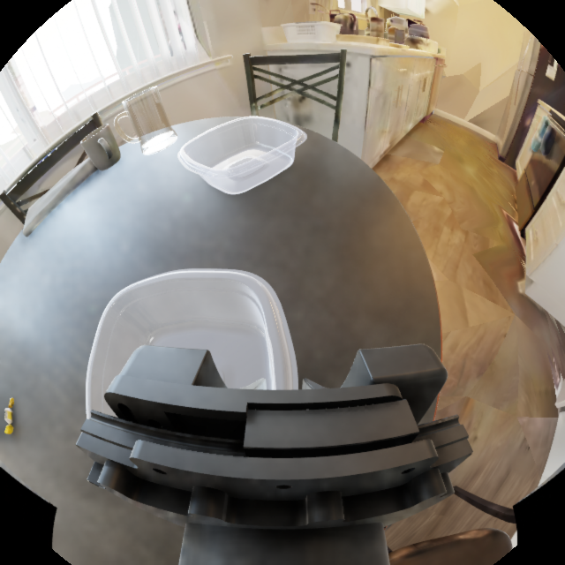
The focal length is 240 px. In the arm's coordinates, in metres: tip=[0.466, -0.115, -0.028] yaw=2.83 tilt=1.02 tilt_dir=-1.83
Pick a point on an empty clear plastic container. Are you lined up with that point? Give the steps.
Empty clear plastic container: at (249, 162)
Where the gripper would land if lowered vertically: (288, 389)
Gap right in the image: about -0.040 m
Gap up in the image: about 0.248 m
Image right, in the arm's axes = (cos(yaw), sin(yaw)) = (cos(2.83), sin(2.83)) = (-0.952, 0.307)
Image up, in the arm's axes = (-sin(yaw), cos(yaw)) = (-0.307, -0.952)
Move = gap right * image right + gap up * image up = -0.040 * (-0.952, 0.307) + 0.248 * (-0.307, -0.952) = (-0.038, -0.248) m
Target = tip + move = (0.466, -0.115) + (-0.038, -0.248) = (0.428, -0.363) m
Length of the move = sqrt((-0.038)^2 + (-0.248)^2) = 0.251 m
Lined up (within 0.02 m)? 0.251 >= 0.02, so no
